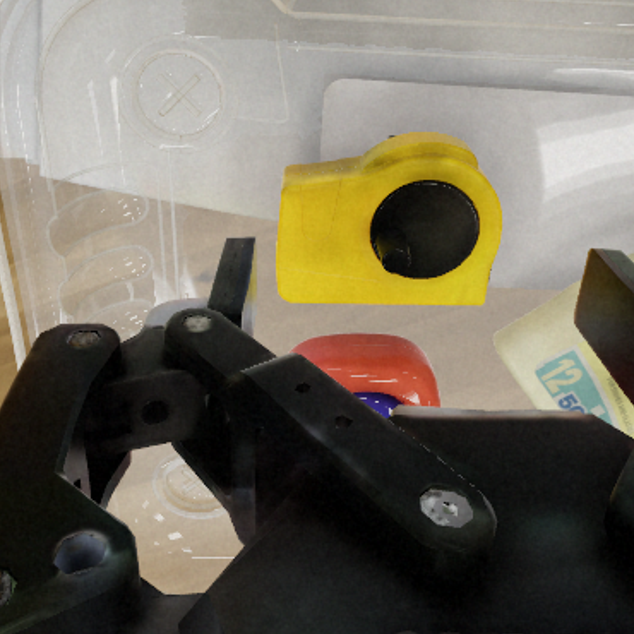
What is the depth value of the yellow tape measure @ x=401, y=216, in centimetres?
18.2 centimetres.
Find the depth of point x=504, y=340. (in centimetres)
21.7 centimetres.
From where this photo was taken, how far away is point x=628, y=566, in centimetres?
8.0 centimetres.
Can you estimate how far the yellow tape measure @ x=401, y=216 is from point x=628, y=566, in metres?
0.117 metres.
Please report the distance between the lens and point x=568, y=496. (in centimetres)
8.9 centimetres.
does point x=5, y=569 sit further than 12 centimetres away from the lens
No.
